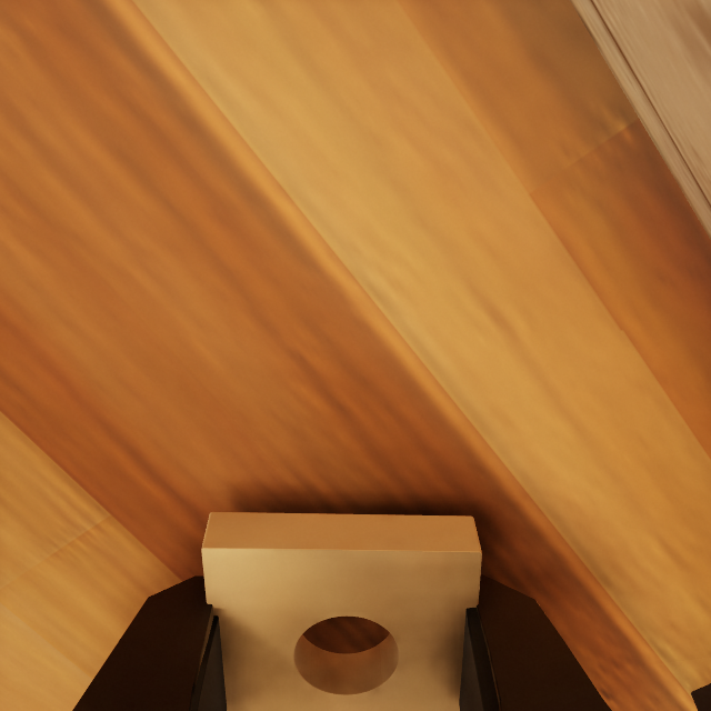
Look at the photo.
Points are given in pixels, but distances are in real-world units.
Point (594, 123) and point (282, 368) sit about 5.9 centimeters from each other.
Point (239, 599) and point (90, 267) sit about 5.6 centimeters from each other.
Point (457, 468) and point (219, 167) sit about 6.3 centimeters from each other.
Point (594, 123) lies at roughly 11.7 centimeters from the camera.
The camera sees point (90, 267) at a depth of 12.8 centimeters.
The camera sees point (282, 368) at a depth of 13.5 centimeters.
The camera is separated from point (274, 394) by 13.7 centimeters.
In this image, the depth of point (457, 468) is roughly 14.2 centimeters.
